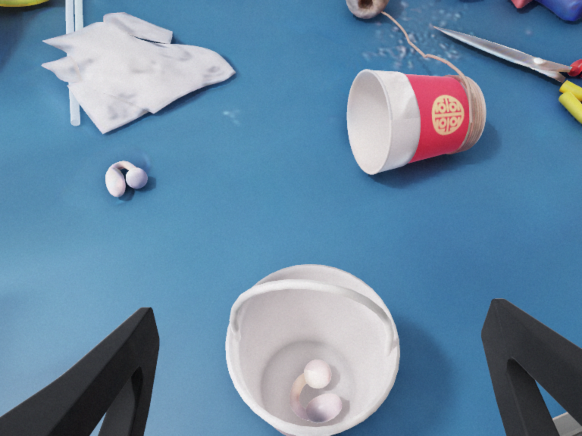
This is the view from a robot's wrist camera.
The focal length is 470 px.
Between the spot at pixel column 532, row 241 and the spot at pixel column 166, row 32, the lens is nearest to the spot at pixel column 532, row 241.
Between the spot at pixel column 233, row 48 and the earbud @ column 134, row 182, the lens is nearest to the earbud @ column 134, row 182.
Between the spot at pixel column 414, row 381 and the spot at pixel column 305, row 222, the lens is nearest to the spot at pixel column 414, row 381.
